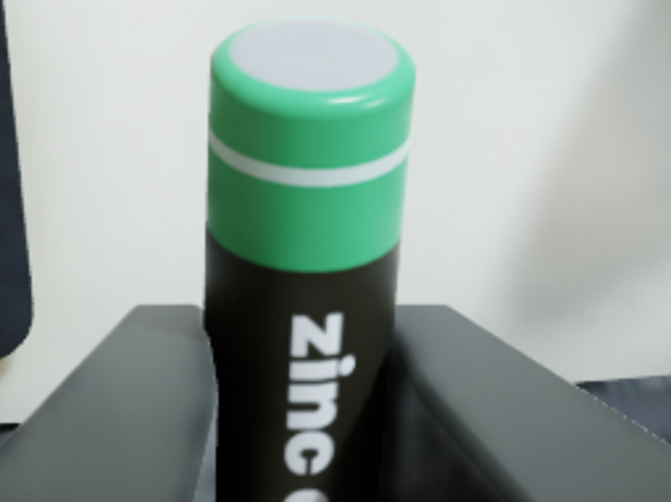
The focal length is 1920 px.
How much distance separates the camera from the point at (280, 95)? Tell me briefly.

3.6 inches, roughly.

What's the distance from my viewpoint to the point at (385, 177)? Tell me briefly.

I'd say 3.8 inches.

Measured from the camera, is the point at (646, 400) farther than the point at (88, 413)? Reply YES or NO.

YES

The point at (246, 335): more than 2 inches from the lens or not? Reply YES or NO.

YES

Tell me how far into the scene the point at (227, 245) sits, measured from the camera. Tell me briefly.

Estimated at 3.8 inches.

